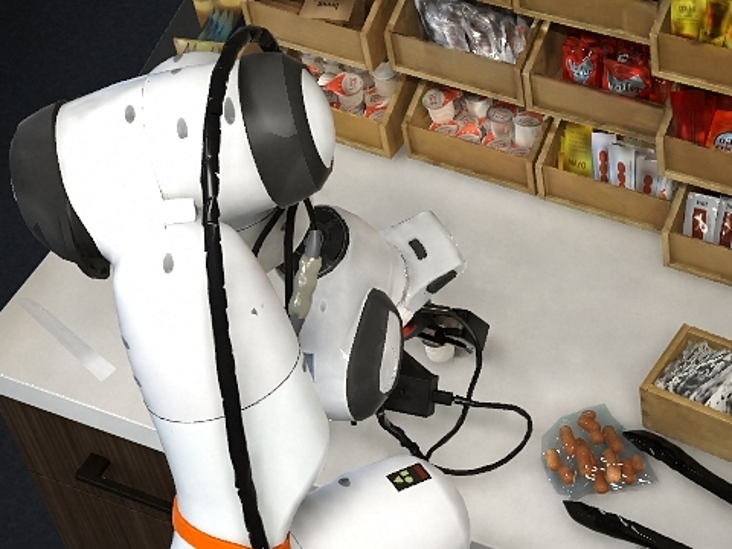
how far away is the translucent strip at pixel (92, 357) from pixel (420, 467)
Answer in feet. Leave out the unit. -> 2.3
The translucent strip at pixel (92, 357): less than 10 ft from camera? (yes/no) -> yes
depth of pixel (281, 313)
Answer in feet. Leave out the unit. -> 4.1
